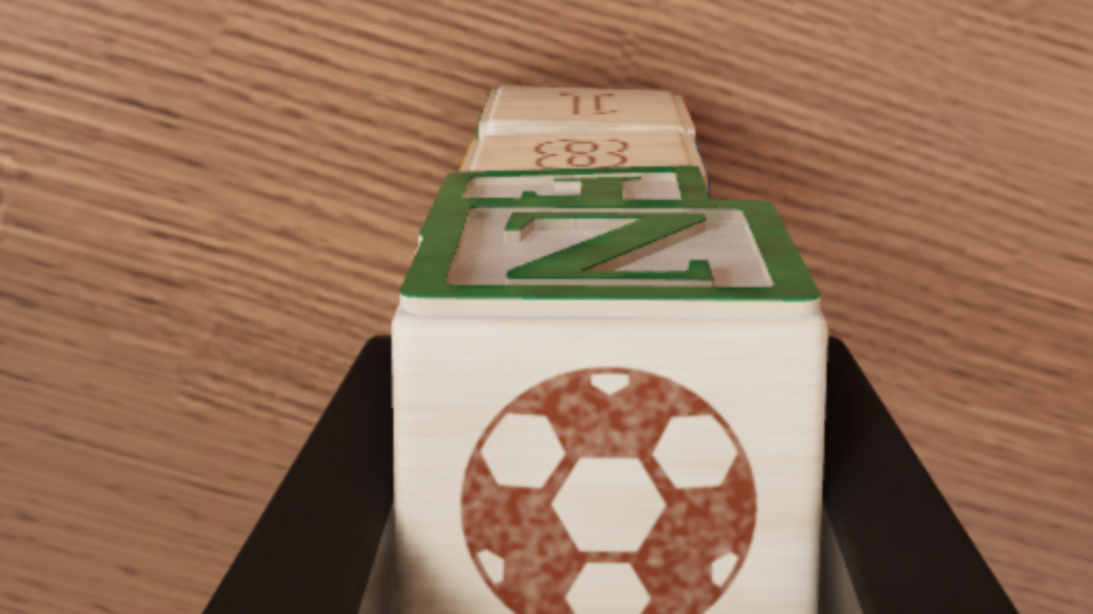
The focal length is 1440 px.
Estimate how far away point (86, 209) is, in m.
0.228
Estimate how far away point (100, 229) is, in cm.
22.8
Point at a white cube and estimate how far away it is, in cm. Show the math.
Position in the image: (600, 427)
Edges: (393, 445), (824, 445)
Size in the image = 824 - 393 = 431 px
True size ≈ 2.9 cm
Distance = focal length * true size / size in the image = 1440 * 2.9 / 431 = 9.7 cm
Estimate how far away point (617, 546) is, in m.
0.099
